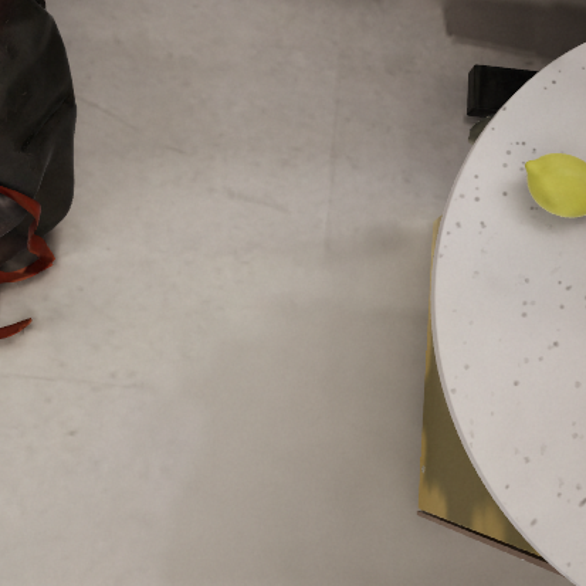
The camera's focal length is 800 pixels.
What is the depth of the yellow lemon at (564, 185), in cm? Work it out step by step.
Actual size ≈ 4.0 cm
Opposite edges: (564, 153), (564, 216)
Size in pixels = 216 - 153 = 63 px
Depth = focal length × actual size / size in pixels = 800 × 4.0 / 63 = 50.8 cm
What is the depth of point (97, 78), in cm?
112.7
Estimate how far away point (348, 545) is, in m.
1.036
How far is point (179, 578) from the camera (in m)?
1.017
